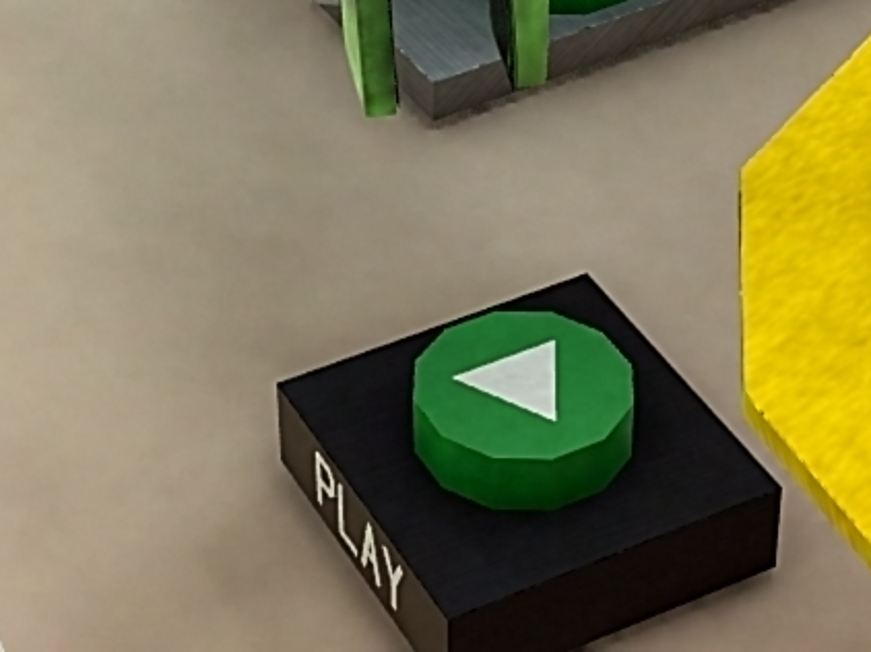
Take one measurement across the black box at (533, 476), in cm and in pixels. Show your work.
Real size ≈ 8.2 cm
Edge pixels: (341, 546), (715, 412)
Size in the image = √((715 − 341)² + (546 − 412)²) = 397 px
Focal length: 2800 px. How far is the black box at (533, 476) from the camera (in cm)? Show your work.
Depth = focal length × real size ÷ size in the image = 2800 × 8.2 ÷ 397 = 57.8 cm
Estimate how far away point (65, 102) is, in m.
0.717
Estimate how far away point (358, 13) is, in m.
0.539
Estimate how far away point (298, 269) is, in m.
0.658
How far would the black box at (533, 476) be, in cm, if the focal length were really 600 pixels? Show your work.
Depth = focal length × real size ÷ size in the image = 600 × 8.2 ÷ 397 = 12.4 cm
